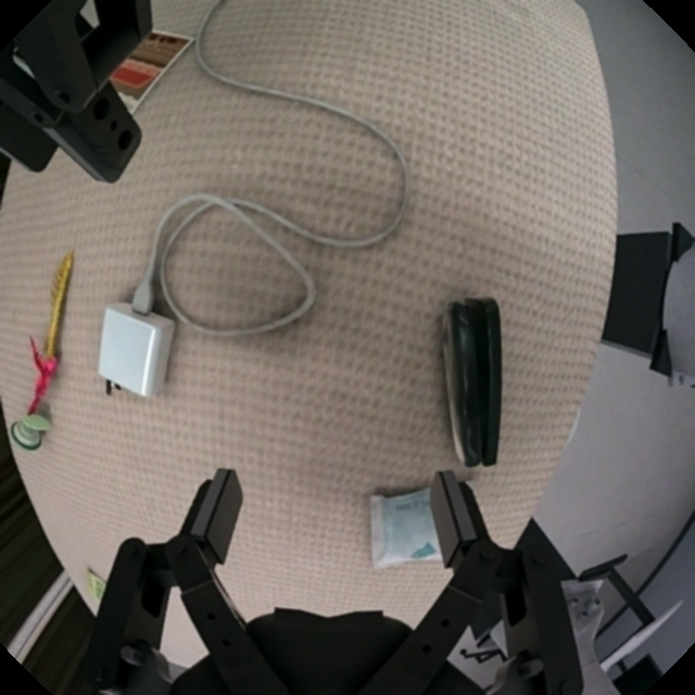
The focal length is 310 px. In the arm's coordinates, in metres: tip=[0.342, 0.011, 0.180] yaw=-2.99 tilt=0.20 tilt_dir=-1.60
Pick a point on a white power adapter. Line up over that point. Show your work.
White power adapter: pixel (123, 350)
Spot straight below the gripper: (334, 403)
Error right in the image ≈ -0.143 m
Error up in the image ≈ 0.045 m
Image right, in the arm's axes = (cos(yaw), sin(yaw)) = (cos(-2.99), sin(-2.99)) = (-0.989, -0.151)
Image up, in the arm's axes = (-sin(yaw), cos(yaw)) = (0.151, -0.989)
Move = error right × image right + error up × image up = -0.143 × (-0.989, -0.151) + 0.045 × (0.151, -0.989) = (0.148, -0.023) m
Target = tip + move = (0.342, 0.011) + (0.148, -0.023) = (0.490, -0.012) m
Length of the move = √(0.148² + (-0.023)²) = 0.150 m
Lined up before moving (within 0.02 m)? 0.150 ≥ 0.02, so no
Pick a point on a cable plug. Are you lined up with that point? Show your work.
Cable plug: pixel (142, 304)
Spot straight below the gripper: (334, 403)
Error right in the image ≈ -0.129 m
Error up in the image ≈ 0.073 m
Image right, in the arm's axes = (cos(yaw), sin(yaw)) = (cos(-2.99), sin(-2.99)) = (-0.989, -0.151)
Image up, in the arm's axes = (-sin(yaw), cos(yaw)) = (0.151, -0.989)
Move = error right × image right + error up × image up = -0.129 × (-0.989, -0.151) + 0.073 × (0.151, -0.989) = (0.139, -0.053) m
Target = tip + move = (0.342, 0.011) + (0.139, -0.053) = (0.481, -0.042) m
Length of the move = √(0.139² + (-0.053)²) = 0.149 m
Lined up (within 0.02 m)? 0.149 ≥ 0.02, so no
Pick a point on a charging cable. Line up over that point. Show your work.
Charging cable: pixel (242, 216)
Spot straight below the gripper: (334, 403)
Error right in the image ≈ -0.047 m
Error up in the image ≈ 0.118 m
Image right, in the arm's axes = (cos(yaw), sin(yaw)) = (cos(-2.99), sin(-2.99)) = (-0.989, -0.151)
Image up, in the arm's axes = (-sin(yaw), cos(yaw)) = (0.151, -0.989)
Move = error right × image right + error up × image up = -0.047 × (-0.989, -0.151) + 0.118 × (0.151, -0.989) = (0.064, -0.110) m
Target = tip + move = (0.342, 0.011) + (0.064, -0.110) = (0.406, -0.099) m
Length of the move = √(0.064² + (-0.110)²) = 0.127 m
Lined up before moving (within 0.02 m)? 0.127 ≥ 0.02, so no
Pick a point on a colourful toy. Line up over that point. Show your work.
Colourful toy: pixel (28, 437)
Spot straight below the gripper: (334, 403)
Error right in the image ≈ -0.312 m
Error up in the image ≈ -0.045 m
Image right, in the arm's axes = (cos(yaw), sin(yaw)) = (cos(-2.99), sin(-2.99)) = (-0.989, -0.151)
Image up, in the arm's axes = (-sin(yaw), cos(yaw)) = (0.151, -0.989)
Move = error right × image right + error up × image up = -0.312 × (-0.989, -0.151) + (-0.045) × (0.151, -0.989) = (0.302, 0.092) m
Target = tip + move = (0.342, 0.011) + (0.302, 0.092) = (0.644, 0.103) m
Length of the move = √(0.302² + 0.092²) = 0.316 m
Lined up before moving (within 0.02 m)? 0.316 ≥ 0.02, so no
